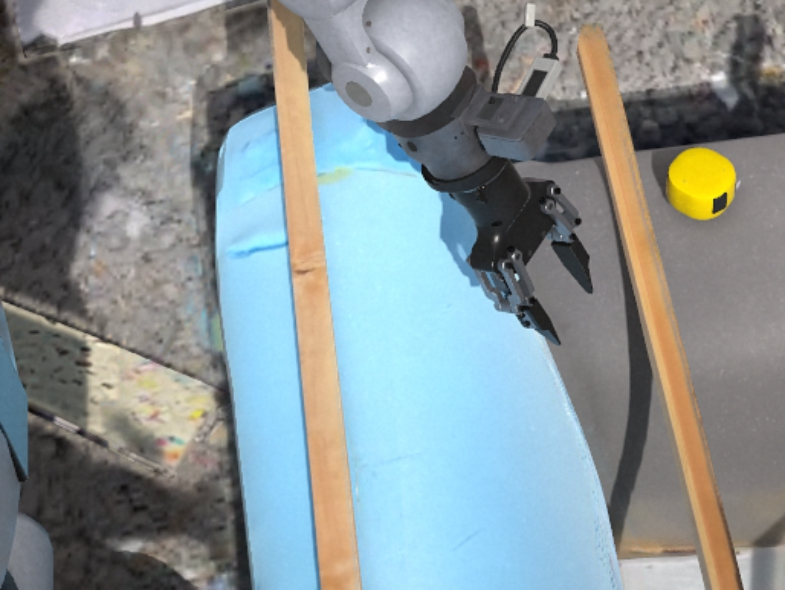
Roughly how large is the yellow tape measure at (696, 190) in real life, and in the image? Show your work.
True size ≈ 6.6 cm
Endpoints: (683, 213), (718, 152)
Apparent size = √((718 - 683)² + (213 - 152)²) = 70 px
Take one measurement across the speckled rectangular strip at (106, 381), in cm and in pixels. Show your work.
True size ≈ 12.2 cm
Endpoints: (84, 437), (120, 348)
Apparent size = √((120 - 84)² + (437 - 348)²) = 96 px
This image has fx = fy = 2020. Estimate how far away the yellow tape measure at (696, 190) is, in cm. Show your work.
Distance = focal length · true size / apparent size = 2020 · 6.6 / 70 = 190.5 cm
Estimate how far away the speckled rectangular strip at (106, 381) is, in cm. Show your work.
Distance = focal length · true size / apparent size = 2020 · 12.2 / 96 = 256.7 cm
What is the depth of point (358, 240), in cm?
168.5
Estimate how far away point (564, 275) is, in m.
1.882
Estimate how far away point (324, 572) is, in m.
1.485
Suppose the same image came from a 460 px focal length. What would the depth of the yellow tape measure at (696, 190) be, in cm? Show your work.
Distance = focal length · true size / apparent size = 460 · 6.6 / 70 = 43.4 cm
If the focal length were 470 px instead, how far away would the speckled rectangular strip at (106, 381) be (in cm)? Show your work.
Distance = focal length · true size / apparent size = 470 · 12.2 / 96 = 59.7 cm
